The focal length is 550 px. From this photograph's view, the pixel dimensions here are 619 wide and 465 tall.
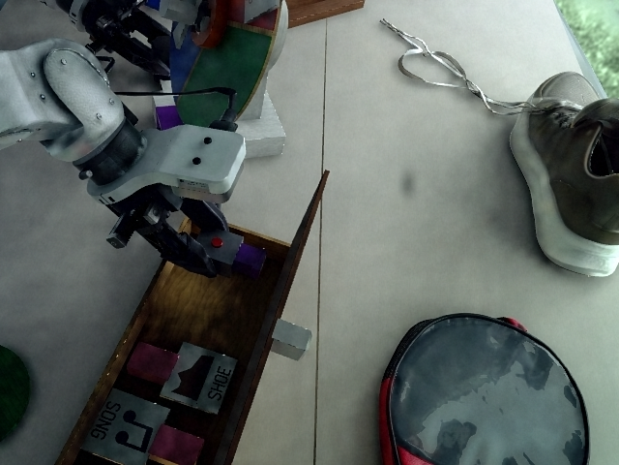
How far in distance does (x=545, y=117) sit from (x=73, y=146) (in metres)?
0.53

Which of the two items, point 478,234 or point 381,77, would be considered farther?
point 381,77

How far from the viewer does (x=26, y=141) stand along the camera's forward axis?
55.0cm

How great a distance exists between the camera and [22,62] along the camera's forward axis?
1.070ft

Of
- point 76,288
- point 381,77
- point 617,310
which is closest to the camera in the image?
point 76,288

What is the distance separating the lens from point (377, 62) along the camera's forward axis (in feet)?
2.42

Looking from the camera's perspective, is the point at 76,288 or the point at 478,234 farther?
the point at 478,234

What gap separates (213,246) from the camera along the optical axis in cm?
45.2

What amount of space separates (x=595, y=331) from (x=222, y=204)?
0.39 metres

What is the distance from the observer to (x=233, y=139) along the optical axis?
37.6 centimetres

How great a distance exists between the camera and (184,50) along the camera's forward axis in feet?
1.78

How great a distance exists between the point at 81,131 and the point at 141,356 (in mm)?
176

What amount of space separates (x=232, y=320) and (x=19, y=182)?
24.5 centimetres

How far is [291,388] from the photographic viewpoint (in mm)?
456

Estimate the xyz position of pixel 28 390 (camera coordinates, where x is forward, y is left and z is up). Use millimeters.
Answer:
(411, 209, -118)

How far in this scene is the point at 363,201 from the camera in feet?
1.94

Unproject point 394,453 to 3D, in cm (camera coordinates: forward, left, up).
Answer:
(41.9, -6.4, -16.8)
